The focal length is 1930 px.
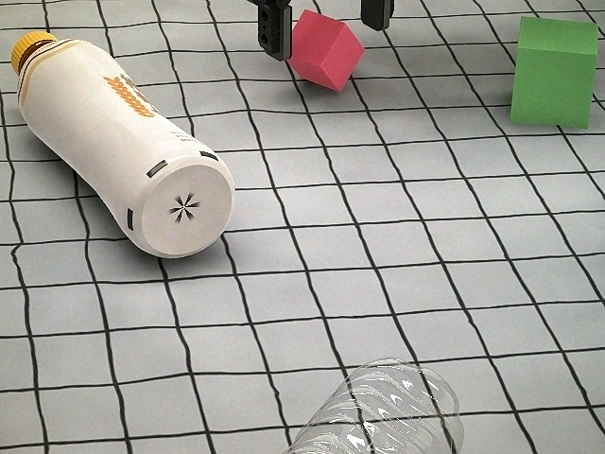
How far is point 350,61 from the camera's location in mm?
1249

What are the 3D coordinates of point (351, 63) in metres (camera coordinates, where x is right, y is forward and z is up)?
(0.032, 1.251, 0.106)

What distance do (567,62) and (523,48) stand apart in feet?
0.095

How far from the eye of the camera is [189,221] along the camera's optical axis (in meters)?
1.049

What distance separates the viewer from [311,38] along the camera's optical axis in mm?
1236

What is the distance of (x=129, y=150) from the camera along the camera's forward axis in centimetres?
104.5

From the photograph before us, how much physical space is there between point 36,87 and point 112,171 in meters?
0.110

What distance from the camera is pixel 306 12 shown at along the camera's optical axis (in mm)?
1246

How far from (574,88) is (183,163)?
300 mm

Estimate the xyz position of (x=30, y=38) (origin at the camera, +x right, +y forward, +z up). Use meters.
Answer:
(-0.167, 1.187, 0.116)

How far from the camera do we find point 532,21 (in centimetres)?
123.4

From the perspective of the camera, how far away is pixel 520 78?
1209mm

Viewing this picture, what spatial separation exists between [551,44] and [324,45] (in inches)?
5.65

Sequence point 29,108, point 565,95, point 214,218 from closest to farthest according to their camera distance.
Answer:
point 214,218 < point 29,108 < point 565,95

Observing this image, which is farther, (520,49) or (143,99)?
(520,49)

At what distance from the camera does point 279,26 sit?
121.5 cm

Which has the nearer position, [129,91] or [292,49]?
[129,91]

